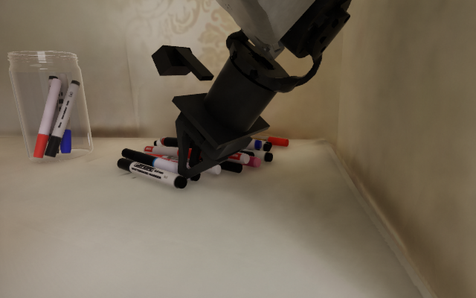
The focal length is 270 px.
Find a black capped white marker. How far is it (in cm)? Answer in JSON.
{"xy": [137, 167], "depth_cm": 36.4}
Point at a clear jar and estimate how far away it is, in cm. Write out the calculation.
Pixel: (41, 109)
Opposite edges: (41, 51), (59, 160)
Apparent span = √((59 − 41)² + (160 − 51)²) = 110 px
Real span ≈ 16.9 cm
Distance = focal length × real span ÷ apparent span = 270 × 16.9 ÷ 110 = 41.5 cm
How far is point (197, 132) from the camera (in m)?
0.28
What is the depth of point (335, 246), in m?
0.20
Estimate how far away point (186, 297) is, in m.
0.16
